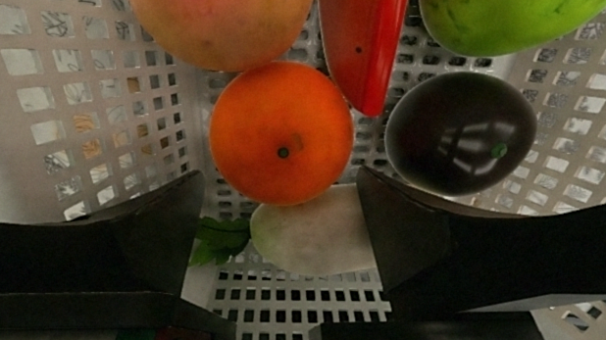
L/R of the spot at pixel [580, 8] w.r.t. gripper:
right
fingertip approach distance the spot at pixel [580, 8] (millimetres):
11
